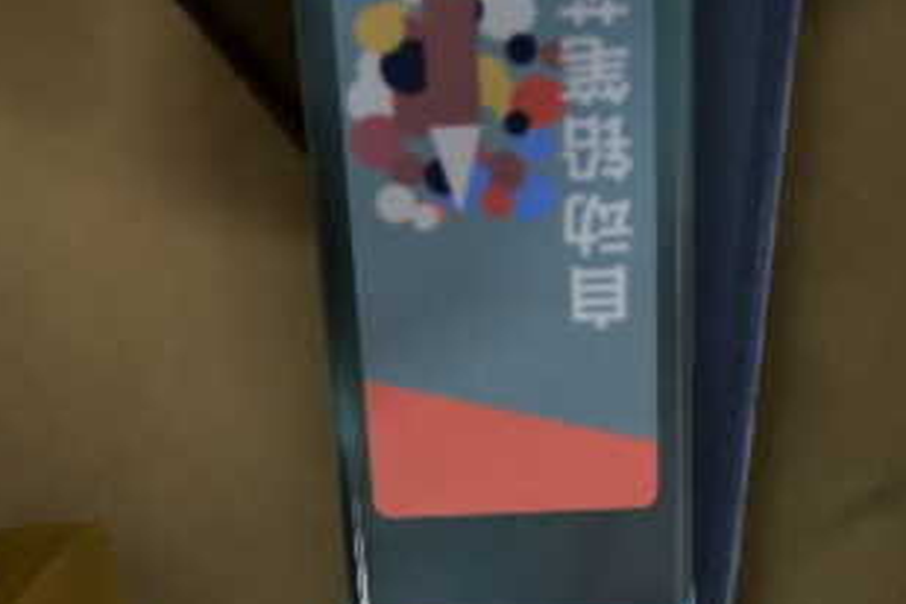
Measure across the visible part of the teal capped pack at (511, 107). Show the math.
Actual size ~ 3.0 cm
Edges: (304, 107), (691, 107)
Apparent size = 691 - 304 = 387 px
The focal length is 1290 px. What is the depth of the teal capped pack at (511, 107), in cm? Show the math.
Depth = focal length * actual size / apparent size = 1290 * 3.0 / 387 = 10.0 cm
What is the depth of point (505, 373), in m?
0.107
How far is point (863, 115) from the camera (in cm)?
12.1
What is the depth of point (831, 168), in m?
0.123
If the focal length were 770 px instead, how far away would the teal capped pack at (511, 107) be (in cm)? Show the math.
Depth = focal length * actual size / apparent size = 770 * 3.0 / 387 = 6.0 cm
